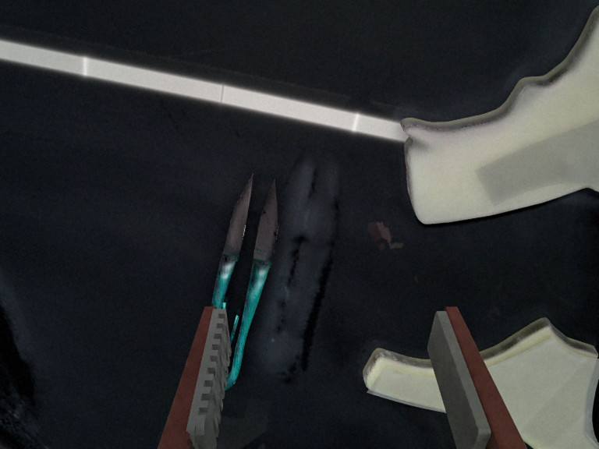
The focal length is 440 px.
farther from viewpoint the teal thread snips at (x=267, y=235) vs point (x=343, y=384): point (x=343, y=384)
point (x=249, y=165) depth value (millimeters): 180
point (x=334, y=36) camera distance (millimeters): 160
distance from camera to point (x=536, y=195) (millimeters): 176
